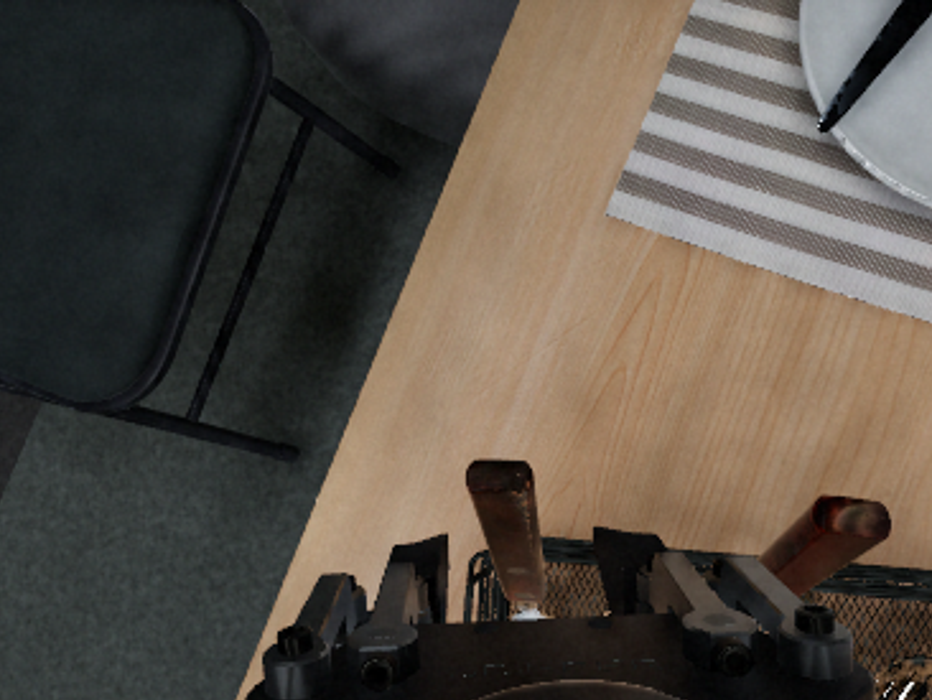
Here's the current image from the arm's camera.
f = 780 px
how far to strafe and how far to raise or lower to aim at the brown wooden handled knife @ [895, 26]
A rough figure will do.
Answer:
right: 19 centimeters, up: 20 centimeters
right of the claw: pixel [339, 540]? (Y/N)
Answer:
N
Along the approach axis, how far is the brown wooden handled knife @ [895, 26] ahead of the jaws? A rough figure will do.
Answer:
approx. 17 centimeters
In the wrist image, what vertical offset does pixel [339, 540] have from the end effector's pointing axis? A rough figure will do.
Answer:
down: 5 centimeters
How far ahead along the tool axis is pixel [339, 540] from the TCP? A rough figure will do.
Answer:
approx. 18 centimeters
